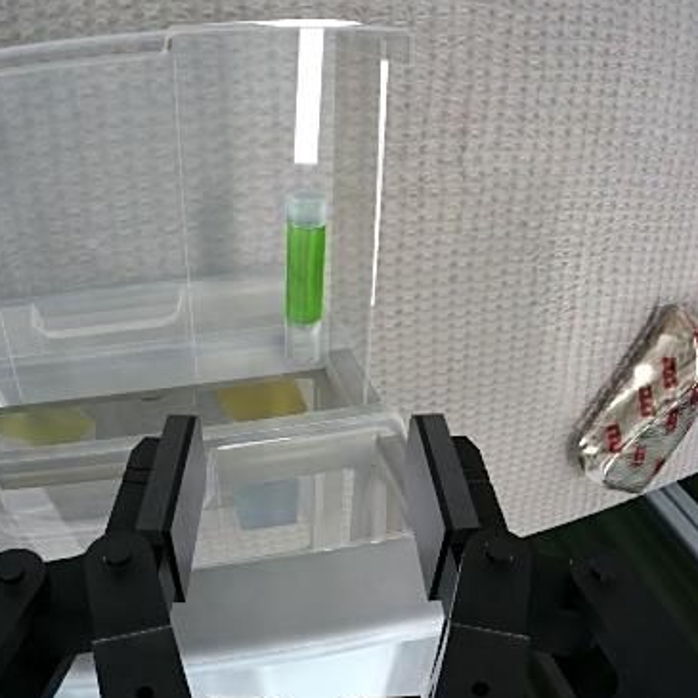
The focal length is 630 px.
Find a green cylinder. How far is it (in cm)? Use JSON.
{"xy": [310, 297], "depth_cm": 24.2}
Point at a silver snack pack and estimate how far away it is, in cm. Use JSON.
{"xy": [643, 415], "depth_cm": 41.4}
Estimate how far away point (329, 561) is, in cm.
16.2
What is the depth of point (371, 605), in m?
0.15
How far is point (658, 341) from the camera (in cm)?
40.7
